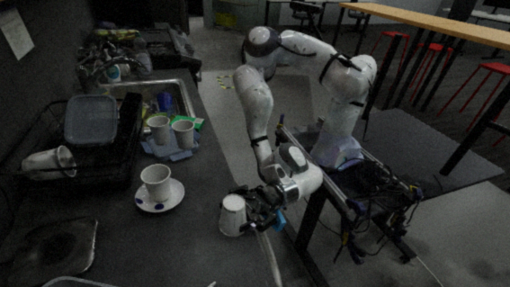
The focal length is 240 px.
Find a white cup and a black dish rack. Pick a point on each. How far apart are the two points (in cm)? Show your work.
White cup: pixel (235, 212), depth ≈ 58.8 cm
Black dish rack: pixel (93, 165), depth ≈ 63.9 cm
Difference in the image plane ≈ 39.1 cm
Depth difference = 63.9 − 58.8 = 5.1 cm
Straight-line distance = √(difference in the image plane² + depth difference²) = √(39.1² + 5.1²) = 39.4 cm
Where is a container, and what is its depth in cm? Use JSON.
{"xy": [92, 130], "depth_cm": 80.6}
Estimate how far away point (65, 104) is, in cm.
110.8
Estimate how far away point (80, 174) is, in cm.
76.9
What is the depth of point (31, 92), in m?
0.85
